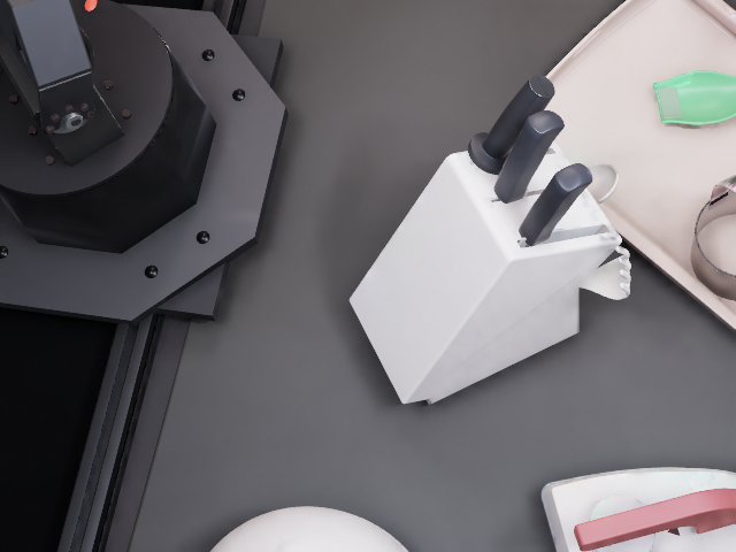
The dark knife handle at (536, 136) and the grey cylinder at (720, 288) differ in depth, and the closer of them is the dark knife handle.
The camera's distance to the white utensil at (613, 274) comes out to 712 mm.
Pixel (169, 374) sits 807 mm from the camera.
The scene depth at pixel (557, 200) is 633 mm.
